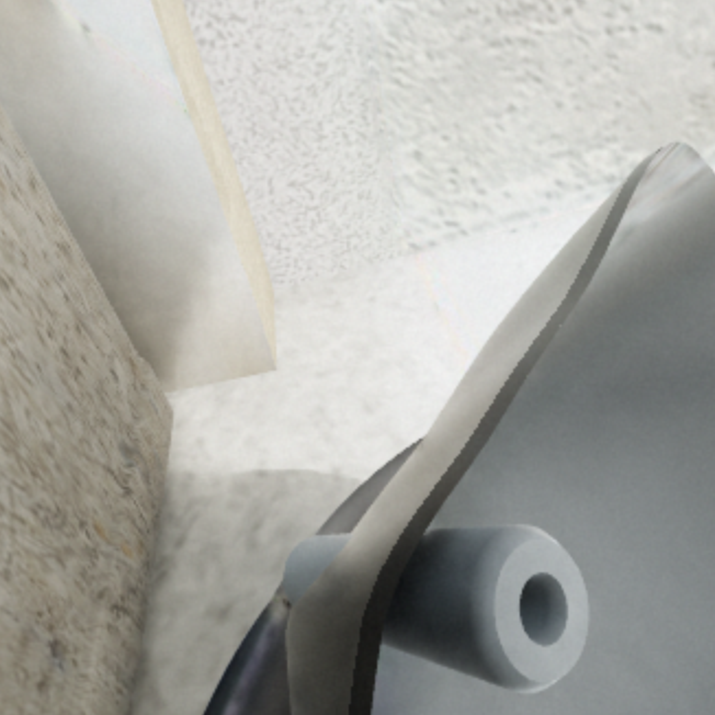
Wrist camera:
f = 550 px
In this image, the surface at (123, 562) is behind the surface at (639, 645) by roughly 6.6 inches.
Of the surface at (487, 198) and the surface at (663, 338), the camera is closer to the surface at (663, 338).
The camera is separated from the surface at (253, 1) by 20.8 inches.
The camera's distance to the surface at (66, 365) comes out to 13.9 inches.
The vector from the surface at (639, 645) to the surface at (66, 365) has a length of 13.6 inches.
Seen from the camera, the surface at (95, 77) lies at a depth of 15.9 inches.
